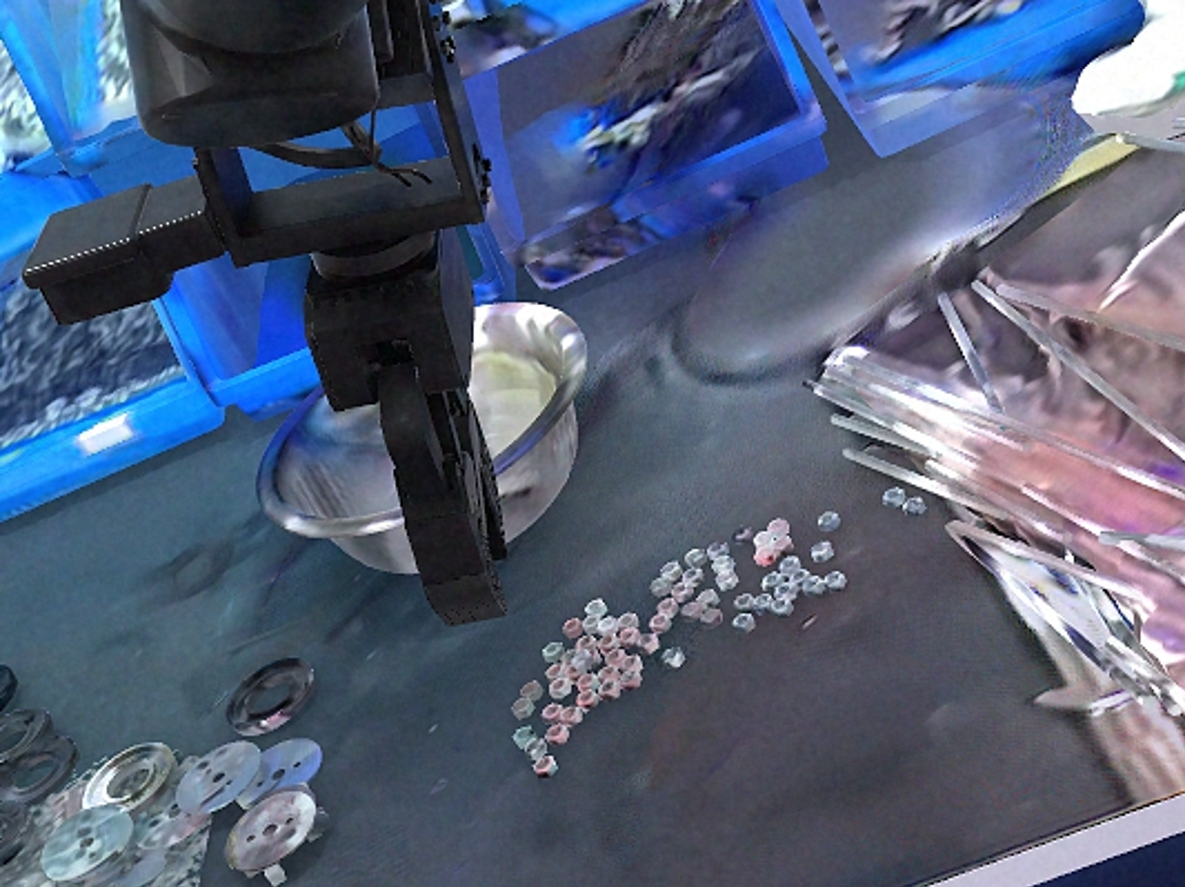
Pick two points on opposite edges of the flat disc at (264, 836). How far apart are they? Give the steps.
True size: about 4.4 cm
Opposite edges: (233, 868), (306, 796)
Size in the image = sqrt((306 - 233)^2 + (868 - 796)^2) = 103 px
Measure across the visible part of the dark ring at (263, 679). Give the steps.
True size: about 4.6 cm
Opposite edges: (229, 723), (310, 669)
Size in the image = sqrt((310 - 229)^2 + (723 - 669)^2) = 97 px
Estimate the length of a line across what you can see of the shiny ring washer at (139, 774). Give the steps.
True size: about 3.7 cm
Opposite edges: (110, 804), (167, 747)
Size in the image = sqrt((167 - 110)^2 + (804 - 747)^2) = 81 px
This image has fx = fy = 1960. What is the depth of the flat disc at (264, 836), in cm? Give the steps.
Distance = focal length * true size / size in the image = 1960 * 4.4 / 103 = 83.7 cm
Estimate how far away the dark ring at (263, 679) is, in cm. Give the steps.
Distance = focal length * true size / size in the image = 1960 * 4.6 / 97 = 92.9 cm
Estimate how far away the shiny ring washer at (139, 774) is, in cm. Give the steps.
Distance = focal length * true size / size in the image = 1960 * 3.7 / 81 = 89.5 cm
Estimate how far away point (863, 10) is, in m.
1.210
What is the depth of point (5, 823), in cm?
94.9
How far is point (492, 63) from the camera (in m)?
1.109
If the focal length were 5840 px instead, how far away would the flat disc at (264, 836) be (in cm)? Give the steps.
Distance = focal length * true size / size in the image = 5840 * 4.4 / 103 = 249.5 cm
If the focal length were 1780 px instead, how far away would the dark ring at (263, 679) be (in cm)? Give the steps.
Distance = focal length * true size / size in the image = 1780 * 4.6 / 97 = 84.4 cm
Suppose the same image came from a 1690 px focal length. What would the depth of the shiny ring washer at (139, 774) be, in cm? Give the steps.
Distance = focal length * true size / size in the image = 1690 * 3.7 / 81 = 77.2 cm
